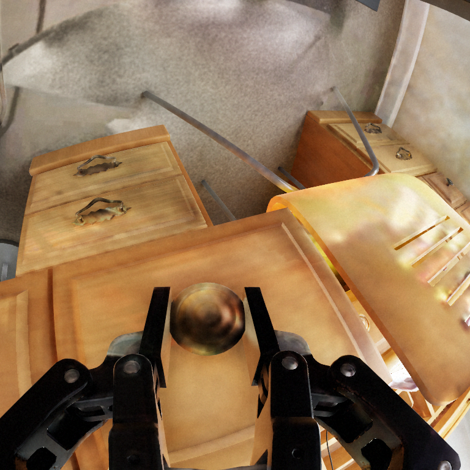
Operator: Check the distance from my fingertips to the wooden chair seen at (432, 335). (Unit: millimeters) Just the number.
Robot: 258
